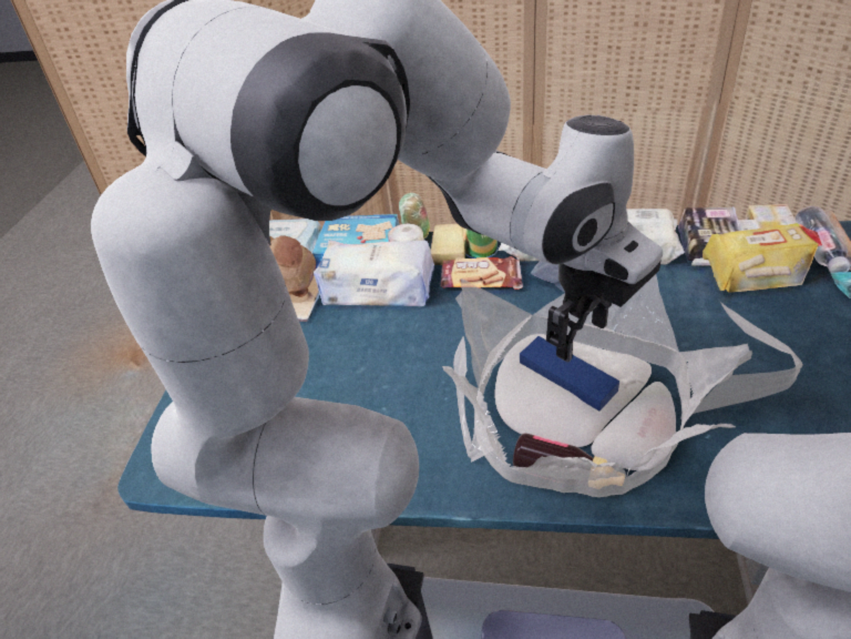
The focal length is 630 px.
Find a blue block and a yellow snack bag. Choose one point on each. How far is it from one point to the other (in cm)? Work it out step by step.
Blue block: pixel (541, 355), depth ≈ 101.9 cm
Yellow snack bag: pixel (771, 260), depth ≈ 112.7 cm
Difference across the image ≈ 46.0 cm
Depth difference = 112.7 − 101.9 = 10.8 cm
Straight-line distance = √(difference across the image² + depth difference²) = √(46.0² + 10.8²) = 47.3 cm
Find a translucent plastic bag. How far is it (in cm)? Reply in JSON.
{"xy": [484, 310], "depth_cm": 104.2}
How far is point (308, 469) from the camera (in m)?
0.527
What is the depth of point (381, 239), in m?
1.349
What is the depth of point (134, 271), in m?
0.375
